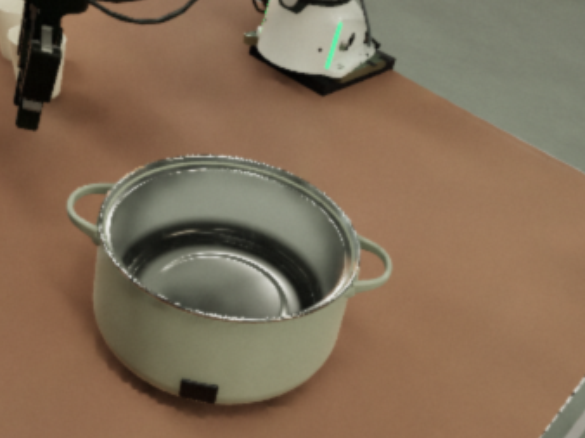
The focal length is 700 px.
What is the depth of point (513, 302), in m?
0.86
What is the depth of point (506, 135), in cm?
119.3
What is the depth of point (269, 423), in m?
0.66
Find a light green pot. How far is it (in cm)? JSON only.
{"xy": [206, 319], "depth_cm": 56.7}
